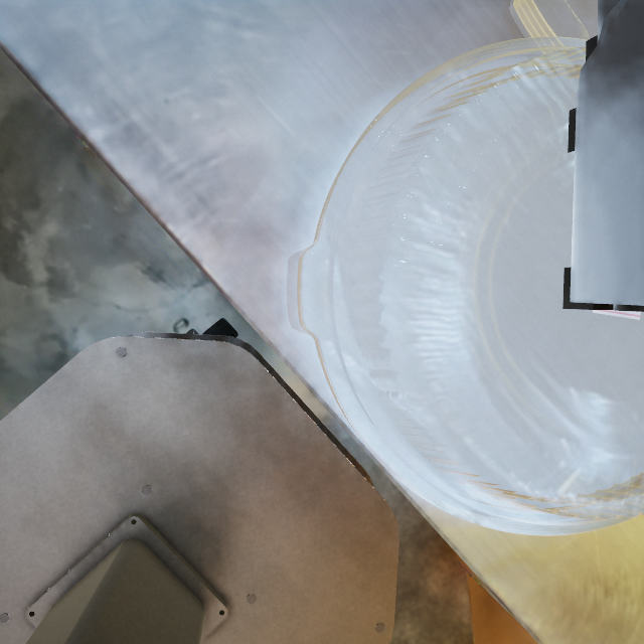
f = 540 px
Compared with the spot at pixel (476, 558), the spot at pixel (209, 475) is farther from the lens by 41 cm.
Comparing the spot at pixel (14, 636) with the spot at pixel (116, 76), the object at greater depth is the spot at pixel (14, 636).
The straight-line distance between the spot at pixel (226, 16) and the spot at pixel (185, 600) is 63 cm.
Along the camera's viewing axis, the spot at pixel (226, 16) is 26 cm out.
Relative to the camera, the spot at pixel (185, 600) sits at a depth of 65 cm.
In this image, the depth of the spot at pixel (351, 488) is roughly 71 cm.
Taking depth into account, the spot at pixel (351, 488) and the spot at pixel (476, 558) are 44 cm apart.
